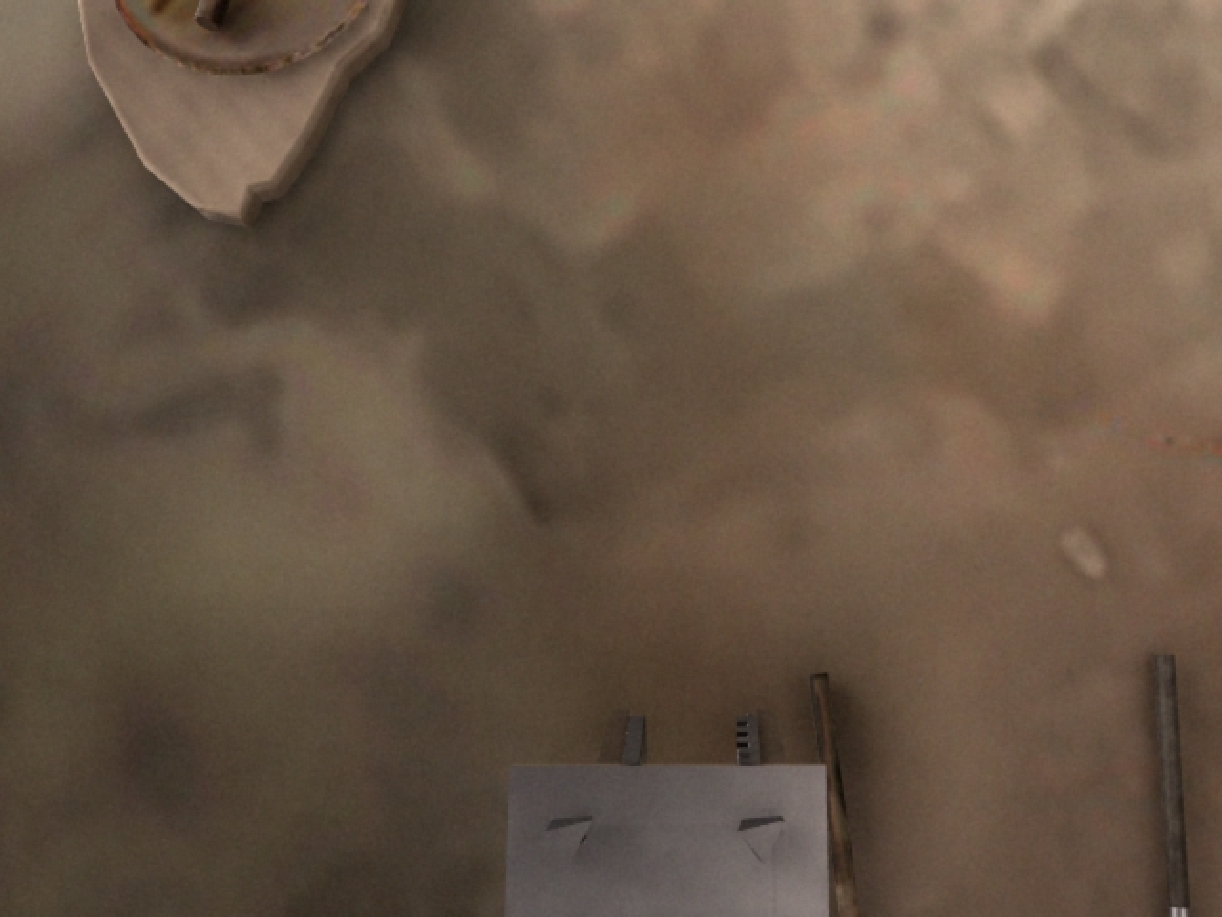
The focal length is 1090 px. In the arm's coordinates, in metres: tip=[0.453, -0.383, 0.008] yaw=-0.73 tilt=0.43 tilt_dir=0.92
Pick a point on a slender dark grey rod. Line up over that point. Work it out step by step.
Slender dark grey rod: pixel (1165, 707)
Spot straight below the gripper: (701, 731)
Error right in the image ≈ 0.101 m
Error up in the image ≈ 0.006 m
Image right, in the arm's axes = (cos(yaw), sin(yaw)) = (cos(-0.73), sin(-0.73)) = (0.745, -0.667)
Image up, in the arm's axes = (-sin(yaw), cos(yaw)) = (0.667, 0.745)
Move = error right × image right + error up × image up = 0.101 × (0.745, -0.667) + 0.006 × (0.667, 0.745) = (0.079, -0.063) m
New position = tip + move = (0.453, -0.383) + (0.079, -0.063) = (0.532, -0.446) m
Length of the move = √(0.079² + (-0.063)²) = 0.101 m
Lined up already (within 0.02 m)? 0.101 ≥ 0.02, so no
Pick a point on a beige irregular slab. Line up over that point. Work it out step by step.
Beige irregular slab: pixel (172, 127)
Spot straight below the gripper: (701, 731)
Error right in the image ≈ -0.128 m
Error up in the image ≈ 0.143 m
Image right, in the arm's axes = (cos(yaw), sin(yaw)) = (cos(-0.73), sin(-0.73)) = (0.745, -0.667)
Image up, in the arm's axes = (-sin(yaw), cos(yaw)) = (0.667, 0.745)
Move = error right × image right + error up × image up = -0.128 × (0.745, -0.667) + 0.143 × (0.667, 0.745) = (0.000, 0.192) m
New position = tip + move = (0.453, -0.383) + (0.000, 0.192) = (0.453, -0.191) m
Length of the move = √(0.000² + 0.192²) = 0.192 m
Lined up already (within 0.02 m)? 0.192 ≥ 0.02, so no
